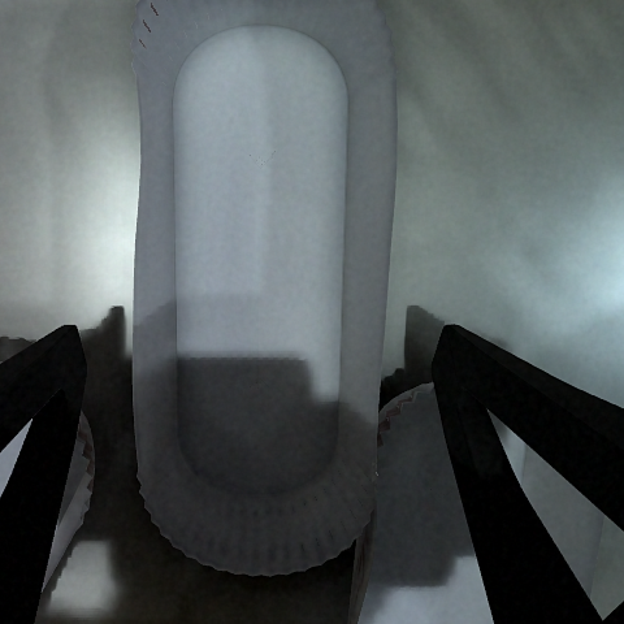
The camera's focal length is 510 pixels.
Prompt: Please tell me the depth of the point at <477, 232> as seen from the camera.
Response: About 14.6cm

Prompt: How much reach is still needed along the approach axis to get level with the point at <533, 57>?
Response: About 6.5cm

Prompt: Is the point at <196, 239> right of the gripper or left of it?
Response: Left

Prompt: How far does the hand have to reach forward to get level with the point at <196, 239>?
Response: About 3.9cm

Prompt: The point at <533, 57> sideways from the fingers: how far?
Response: Right by 7.6cm

Prompt: does the gripper need to shift left to line up with the point at <477, 232>
Return a boolean.
Response: False

